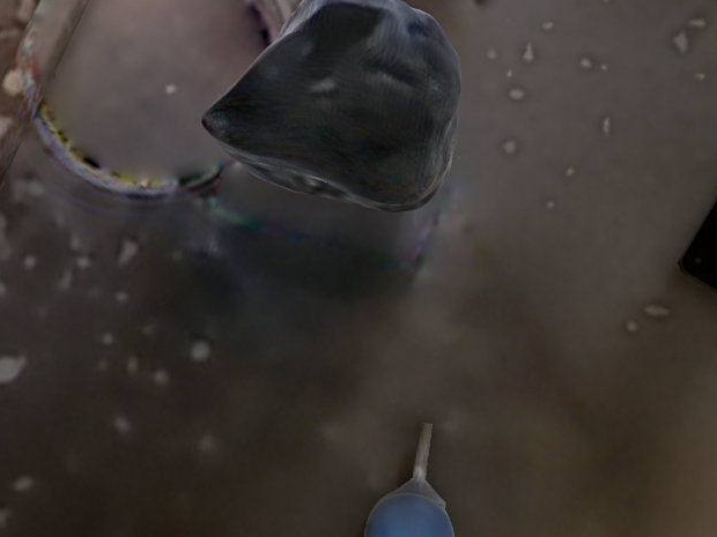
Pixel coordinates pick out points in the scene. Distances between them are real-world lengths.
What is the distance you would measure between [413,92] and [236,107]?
10.9 cm

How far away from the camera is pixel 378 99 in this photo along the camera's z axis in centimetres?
60.3

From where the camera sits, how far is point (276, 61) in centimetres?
60.3

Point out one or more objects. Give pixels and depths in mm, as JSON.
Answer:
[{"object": "long brownish pole", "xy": [36, 77], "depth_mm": 812}, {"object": "black bag", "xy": [311, 127], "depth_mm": 616}]

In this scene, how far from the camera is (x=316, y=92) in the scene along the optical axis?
1.979 feet

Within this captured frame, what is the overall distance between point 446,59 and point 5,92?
1.228 ft

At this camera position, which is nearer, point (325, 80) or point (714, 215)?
point (325, 80)

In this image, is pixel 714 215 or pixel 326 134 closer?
pixel 326 134

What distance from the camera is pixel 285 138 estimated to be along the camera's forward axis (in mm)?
634

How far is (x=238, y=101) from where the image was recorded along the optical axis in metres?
0.62

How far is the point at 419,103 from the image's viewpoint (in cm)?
61.5

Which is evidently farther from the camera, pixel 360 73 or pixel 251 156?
pixel 251 156

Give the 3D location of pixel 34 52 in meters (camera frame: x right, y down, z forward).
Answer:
(-0.257, -0.171, 0.812)

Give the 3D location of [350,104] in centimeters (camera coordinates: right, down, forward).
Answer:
(-0.4, -9.6, 60.0)

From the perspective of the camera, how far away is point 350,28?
1.947 feet

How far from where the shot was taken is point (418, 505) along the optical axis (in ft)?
2.42

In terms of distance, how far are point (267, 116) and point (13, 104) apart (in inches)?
11.26

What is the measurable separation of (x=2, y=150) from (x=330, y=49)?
0.34m
